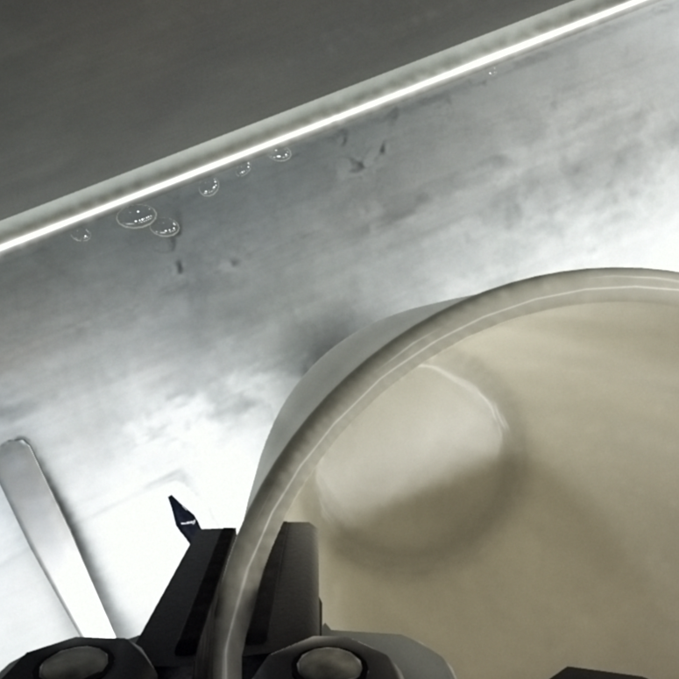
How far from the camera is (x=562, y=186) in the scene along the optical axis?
0.186 meters

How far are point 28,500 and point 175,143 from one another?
107mm

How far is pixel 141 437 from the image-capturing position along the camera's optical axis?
6.84 inches

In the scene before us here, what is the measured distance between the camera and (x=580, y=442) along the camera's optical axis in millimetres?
140

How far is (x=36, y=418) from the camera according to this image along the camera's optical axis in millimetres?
168

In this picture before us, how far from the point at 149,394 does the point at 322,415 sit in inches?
4.77

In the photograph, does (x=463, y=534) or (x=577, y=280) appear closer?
(x=577, y=280)

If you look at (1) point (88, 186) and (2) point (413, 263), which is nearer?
(1) point (88, 186)

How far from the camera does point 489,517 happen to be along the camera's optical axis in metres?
0.161

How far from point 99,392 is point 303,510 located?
6.9 centimetres

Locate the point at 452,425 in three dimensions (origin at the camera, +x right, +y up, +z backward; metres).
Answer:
(0.029, -0.022, -0.158)

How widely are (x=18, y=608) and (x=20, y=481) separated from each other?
40mm

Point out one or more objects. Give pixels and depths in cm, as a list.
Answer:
- spoon (18,485): 16.6 cm

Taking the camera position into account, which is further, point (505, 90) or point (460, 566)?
point (505, 90)

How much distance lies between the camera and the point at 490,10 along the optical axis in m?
0.147

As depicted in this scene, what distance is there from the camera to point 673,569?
0.384 ft

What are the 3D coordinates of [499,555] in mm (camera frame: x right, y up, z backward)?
(39, -53, -154)

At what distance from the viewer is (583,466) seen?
0.141 meters
